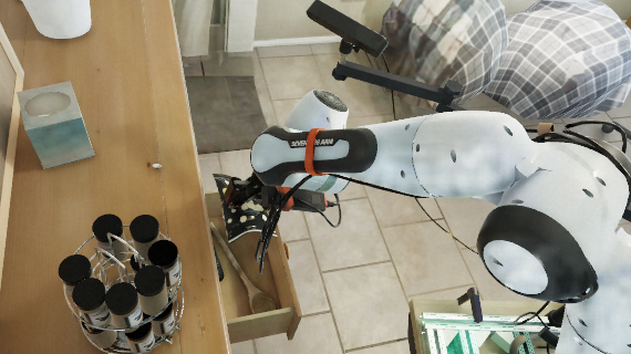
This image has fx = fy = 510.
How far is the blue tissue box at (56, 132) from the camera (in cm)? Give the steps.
Actual size ~ 17.1 cm
Opposite edges: (42, 86), (66, 163)
Size in pixels = sqrt((66 - 42)**2 + (163 - 86)**2) = 81 px
Distance = focal length * actual size / size in pixels = 510 * 17.1 / 81 = 107.7 cm
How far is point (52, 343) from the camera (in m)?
0.886
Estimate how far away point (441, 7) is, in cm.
211.9
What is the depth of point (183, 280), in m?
0.986
